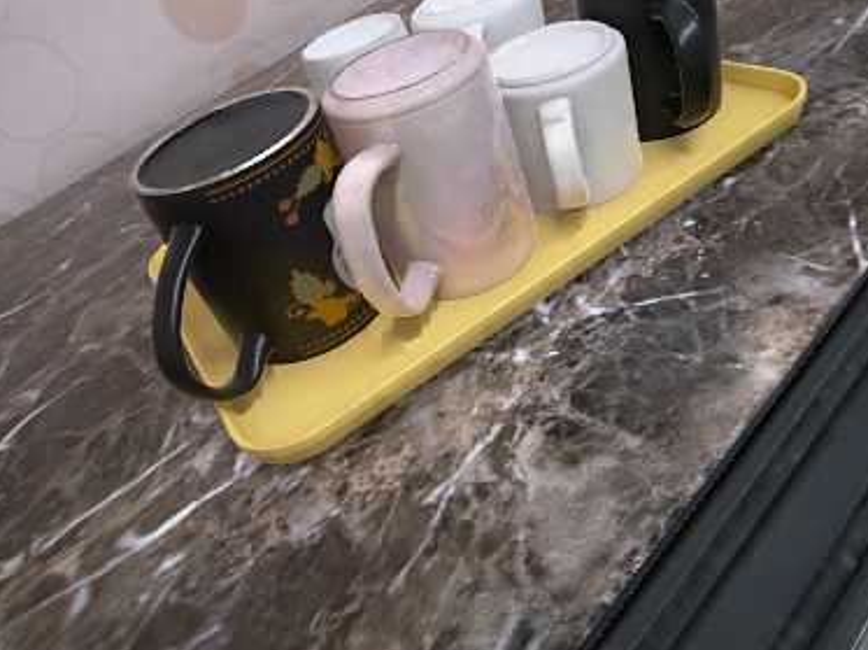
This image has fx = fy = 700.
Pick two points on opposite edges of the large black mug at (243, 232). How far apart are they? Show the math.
Actual span: about 14.6 cm
Endpoints: (215, 107), (273, 365)
Apparent span = sqrt((273 - 215)^2 + (365 - 107)^2) = 264 px
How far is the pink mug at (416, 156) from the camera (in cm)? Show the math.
Actual span: about 13.8 cm
Endpoints: (384, 44), (457, 300)
Apparent span = sqrt((457 - 384)^2 + (300 - 44)^2) = 266 px
Distance = focal length * actual span / apparent span = 700 * 13.8 / 266 = 36.3 cm
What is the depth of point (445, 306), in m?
0.37
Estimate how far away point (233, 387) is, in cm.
34.4
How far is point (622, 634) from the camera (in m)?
0.22
